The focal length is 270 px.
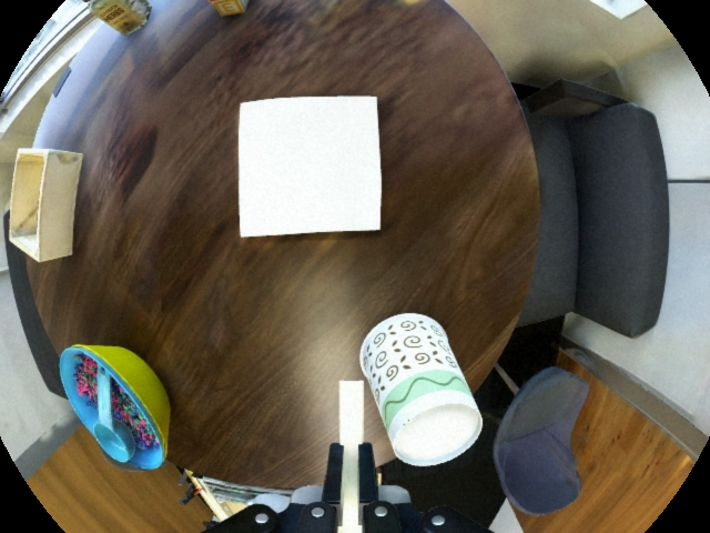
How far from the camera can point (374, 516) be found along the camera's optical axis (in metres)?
0.062

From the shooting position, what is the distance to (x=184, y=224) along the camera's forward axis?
0.221m

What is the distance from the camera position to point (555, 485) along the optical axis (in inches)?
34.19

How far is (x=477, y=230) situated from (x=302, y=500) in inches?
9.37

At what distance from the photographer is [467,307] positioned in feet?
0.800

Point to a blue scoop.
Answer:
(117, 441)

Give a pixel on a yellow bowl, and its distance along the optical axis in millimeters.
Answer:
(129, 371), 197 millimeters

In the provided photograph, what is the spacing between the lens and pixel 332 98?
20.1cm

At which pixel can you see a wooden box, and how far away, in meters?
[60, 178], 0.169 meters

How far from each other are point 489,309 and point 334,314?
6.02 inches

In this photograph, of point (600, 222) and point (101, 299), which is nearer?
point (101, 299)

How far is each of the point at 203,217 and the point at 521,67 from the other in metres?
1.443

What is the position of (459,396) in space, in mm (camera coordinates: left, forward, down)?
(-62, 140, 77)

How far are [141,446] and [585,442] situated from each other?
2.086 metres

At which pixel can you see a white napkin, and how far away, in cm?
(311, 181), 21.5 cm

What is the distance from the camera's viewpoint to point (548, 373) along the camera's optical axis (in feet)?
2.979

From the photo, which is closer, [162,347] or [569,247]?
[162,347]

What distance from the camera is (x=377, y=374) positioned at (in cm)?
19.3

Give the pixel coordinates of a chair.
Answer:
(537,433)

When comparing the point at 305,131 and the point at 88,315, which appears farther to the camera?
the point at 88,315

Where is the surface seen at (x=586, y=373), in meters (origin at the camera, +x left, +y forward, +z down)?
(-1.401, 1.128, 0.648)

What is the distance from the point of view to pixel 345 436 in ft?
0.342

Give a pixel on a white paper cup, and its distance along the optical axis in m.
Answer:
[414, 391], 0.151 m
